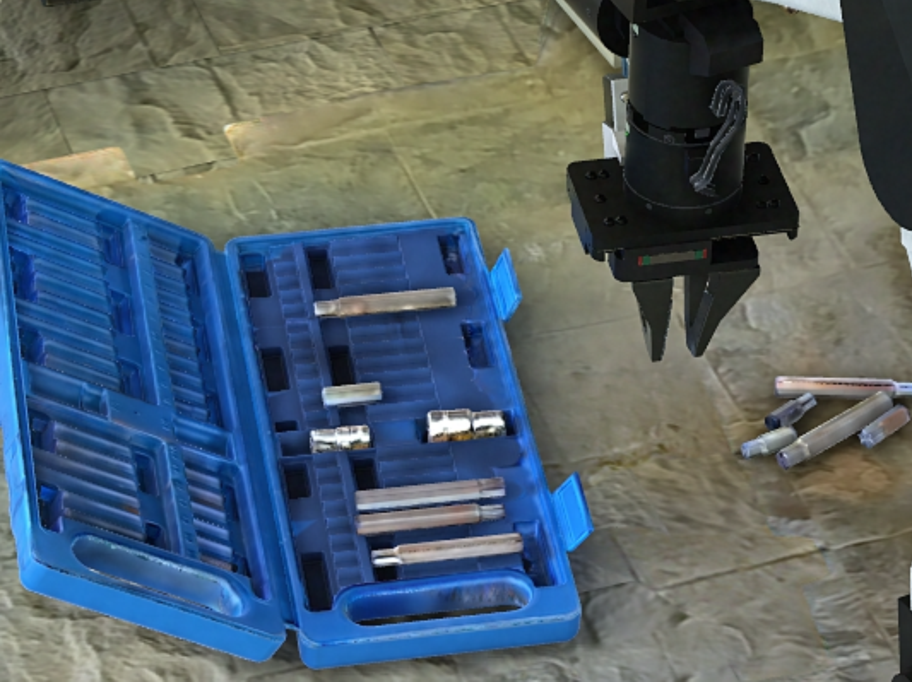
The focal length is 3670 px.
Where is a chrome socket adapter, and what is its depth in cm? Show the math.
Location: (467, 419)
Edges: (427, 426), (506, 422)
Apparent span = √((506 - 427)² + (426 - 422)²) = 79 px
Physical span ≈ 4.0 cm
Depth = focal length × physical span / apparent span = 3670 × 4.0 / 79 = 185.8 cm
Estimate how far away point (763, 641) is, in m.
1.785
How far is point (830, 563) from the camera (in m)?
1.828
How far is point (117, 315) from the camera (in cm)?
189.9
